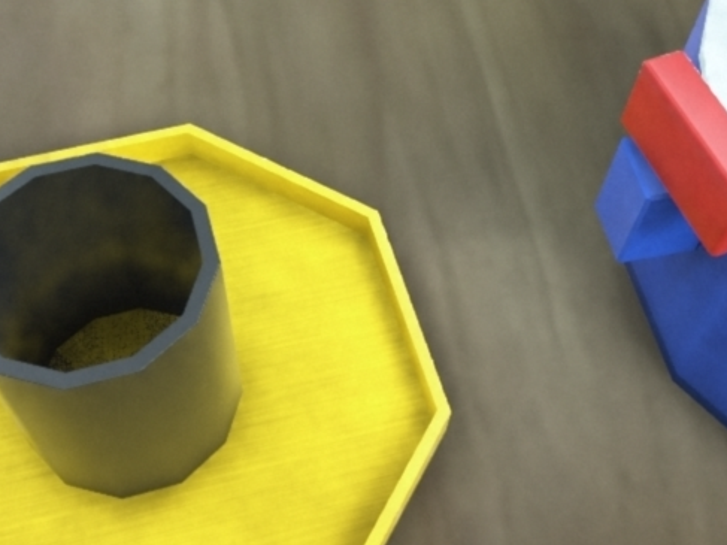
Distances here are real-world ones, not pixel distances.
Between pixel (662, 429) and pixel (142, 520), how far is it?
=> Roughly 6.2 inches
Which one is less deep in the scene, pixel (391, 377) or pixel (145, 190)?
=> Pixel (145, 190)
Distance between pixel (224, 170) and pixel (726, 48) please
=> Roughly 6.6 inches
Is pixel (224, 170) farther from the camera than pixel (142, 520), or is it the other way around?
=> Pixel (224, 170)
